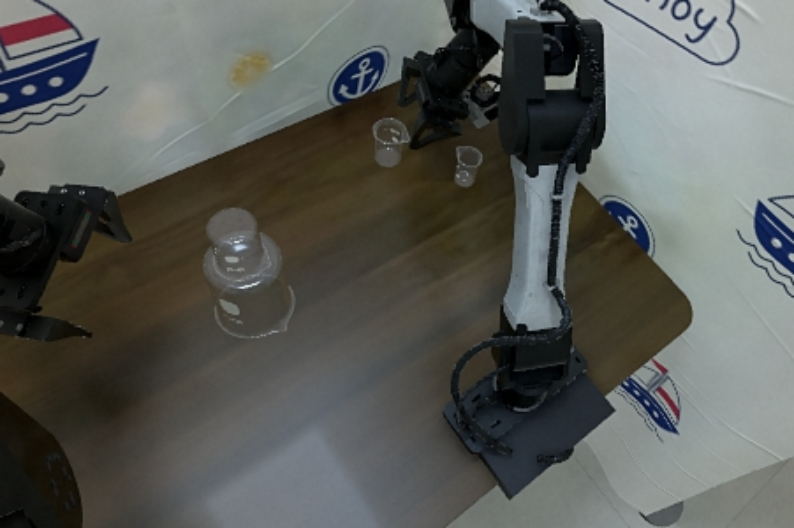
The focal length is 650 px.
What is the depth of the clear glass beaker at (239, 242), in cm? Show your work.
Physical size ≈ 5.1 cm
Opposite edges: (213, 252), (260, 235)
Apparent size = √((260 − 213)² + (252 − 235)²) = 50 px
Depth = focal length × physical size / apparent size = 650 × 5.1 / 50 = 66.3 cm
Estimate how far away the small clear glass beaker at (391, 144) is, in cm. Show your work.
Physical size ≈ 7.4 cm
Opposite edges: (391, 117), (391, 166)
Apparent size = 166 − 117 = 49 px
Depth = focal length × physical size / apparent size = 650 × 7.4 / 49 = 98.2 cm
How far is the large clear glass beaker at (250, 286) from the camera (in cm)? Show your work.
Physical size ≈ 8.4 cm
Opposite edges: (213, 297), (286, 277)
Apparent size = √((286 − 213)² + (297 − 277)²) = 76 px
Depth = focal length × physical size / apparent size = 650 × 8.4 / 76 = 71.8 cm
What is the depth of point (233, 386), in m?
0.79
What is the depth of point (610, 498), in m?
1.55
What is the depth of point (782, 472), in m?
1.67
